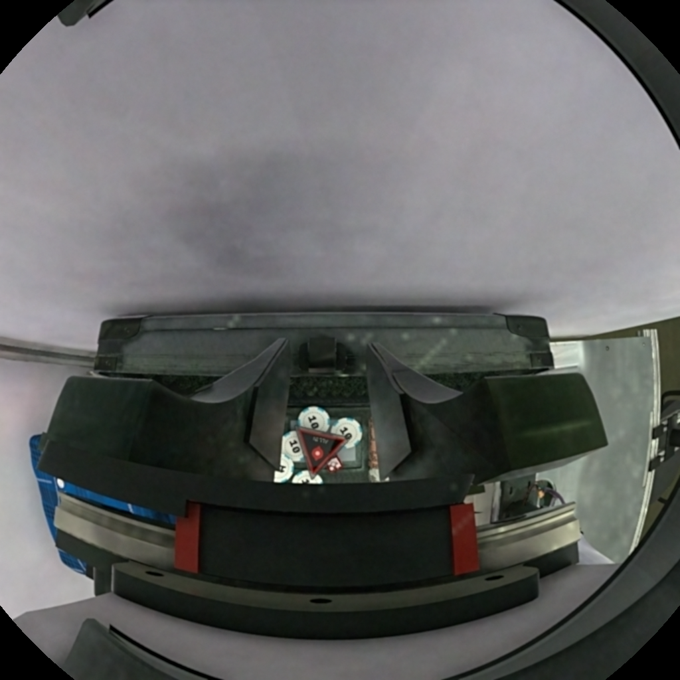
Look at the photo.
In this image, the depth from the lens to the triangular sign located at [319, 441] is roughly 0.34 meters.
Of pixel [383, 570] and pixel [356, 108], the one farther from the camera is pixel [356, 108].
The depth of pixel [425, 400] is 0.07 meters.
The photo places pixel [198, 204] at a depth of 0.07 meters.
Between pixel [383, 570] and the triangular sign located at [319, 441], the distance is 0.34 meters.
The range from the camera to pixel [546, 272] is 0.13 meters.
